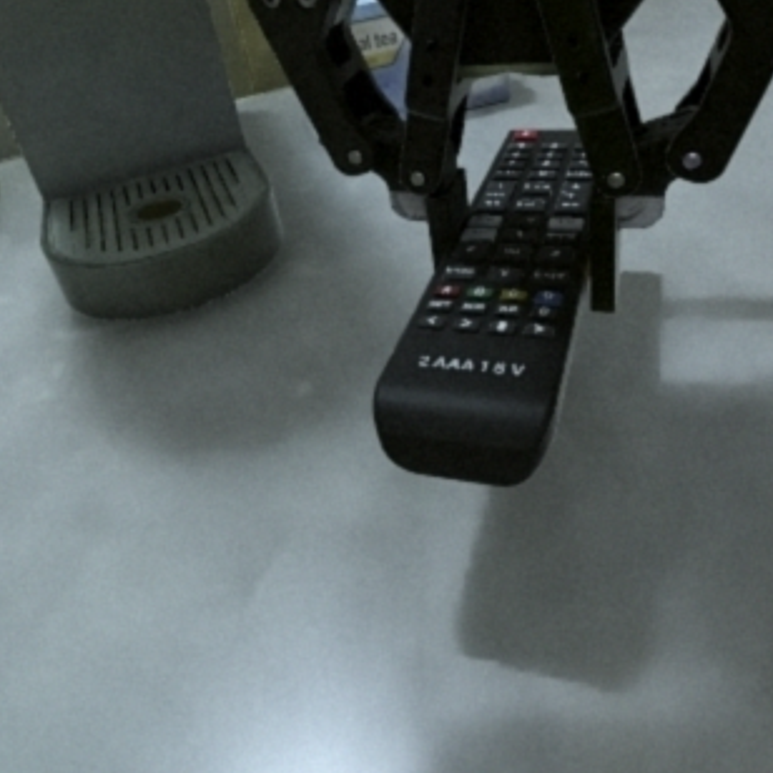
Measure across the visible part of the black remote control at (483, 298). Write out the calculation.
Physical size ~ 4.2 cm
Opposite edges: (427, 286), (579, 319)
Size in the image = sqrt((579 - 427)**2 + (319 - 286)**2) = 156 px
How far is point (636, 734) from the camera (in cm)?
15.9
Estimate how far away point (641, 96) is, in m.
0.46
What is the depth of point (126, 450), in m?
0.26
